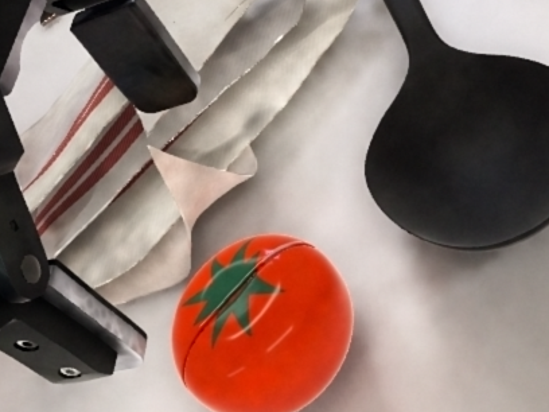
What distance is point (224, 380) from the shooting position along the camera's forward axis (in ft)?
0.823

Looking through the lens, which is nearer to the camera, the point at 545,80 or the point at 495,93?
the point at 545,80

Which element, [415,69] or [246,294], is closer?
[246,294]

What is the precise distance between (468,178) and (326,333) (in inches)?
3.25

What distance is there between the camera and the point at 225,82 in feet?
1.144

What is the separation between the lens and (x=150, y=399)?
0.308 metres

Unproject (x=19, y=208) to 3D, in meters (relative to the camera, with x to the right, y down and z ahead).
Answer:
(-0.050, 0.000, 0.166)

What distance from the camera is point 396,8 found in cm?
32.4

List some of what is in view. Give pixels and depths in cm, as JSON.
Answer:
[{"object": "red tomato", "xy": [273, 364], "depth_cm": 24.7}, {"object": "black serving spoon", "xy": [489, 163], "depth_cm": 29.5}]

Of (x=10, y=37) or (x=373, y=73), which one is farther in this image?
(x=373, y=73)

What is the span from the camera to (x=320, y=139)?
13.63 inches

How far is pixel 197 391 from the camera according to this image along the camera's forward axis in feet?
0.850

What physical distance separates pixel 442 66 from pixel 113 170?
0.149m

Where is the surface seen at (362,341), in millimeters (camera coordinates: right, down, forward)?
(29, 45, 280)

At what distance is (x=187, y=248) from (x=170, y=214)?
19 millimetres

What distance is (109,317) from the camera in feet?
0.612

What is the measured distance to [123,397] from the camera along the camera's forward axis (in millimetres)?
315

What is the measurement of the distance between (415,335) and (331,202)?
0.071 meters
